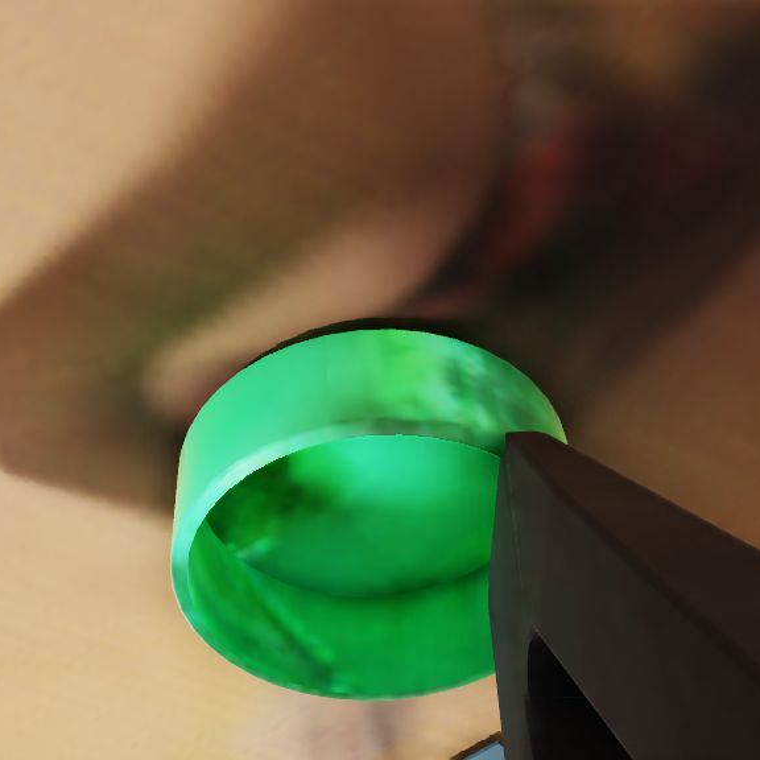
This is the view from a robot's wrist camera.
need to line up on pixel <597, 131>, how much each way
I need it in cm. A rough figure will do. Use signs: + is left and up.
(-3, +3)
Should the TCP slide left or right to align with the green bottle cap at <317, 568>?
right
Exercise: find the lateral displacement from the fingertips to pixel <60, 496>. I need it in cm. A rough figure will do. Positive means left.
+1
